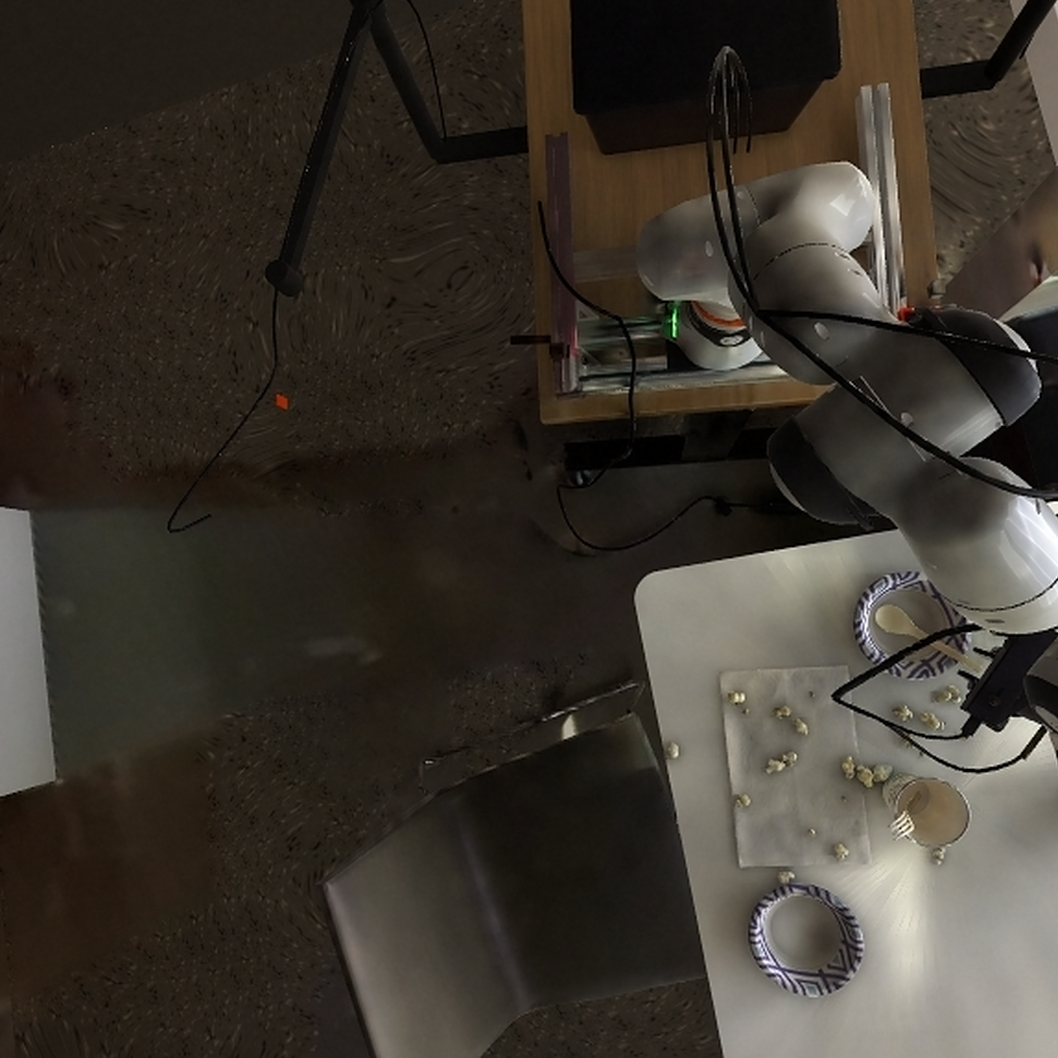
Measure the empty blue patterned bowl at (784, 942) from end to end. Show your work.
Physical span ≈ 15.0 cm
Edges: (768, 976), (843, 901)
Apparent span = √((843 − 768)² + (976 − 901)²) = 106 px
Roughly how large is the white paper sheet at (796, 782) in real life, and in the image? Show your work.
Physical span ≈ 28.1 cm
Edges: (785, 669), (805, 865)
Apparent span = √((805 − 785)² + (865 − 669)²) = 197 px
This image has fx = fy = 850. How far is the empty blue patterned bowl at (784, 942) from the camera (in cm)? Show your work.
Distance from the camera = focal length × physical span / apparent span = 850 × 15.0 / 106 = 120.3 cm
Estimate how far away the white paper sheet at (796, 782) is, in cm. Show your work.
Distance from the camera = focal length × physical span / apparent span = 850 × 28.1 / 197 = 121.2 cm
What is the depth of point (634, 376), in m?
1.309
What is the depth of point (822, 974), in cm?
119.6
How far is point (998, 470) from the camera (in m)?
0.686
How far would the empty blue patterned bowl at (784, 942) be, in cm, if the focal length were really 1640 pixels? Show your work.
Distance from the camera = focal length × physical span / apparent span = 1640 × 15.0 / 106 = 232.1 cm
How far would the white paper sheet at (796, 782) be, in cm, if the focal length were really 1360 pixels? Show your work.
Distance from the camera = focal length × physical span / apparent span = 1360 × 28.1 / 197 = 194.0 cm
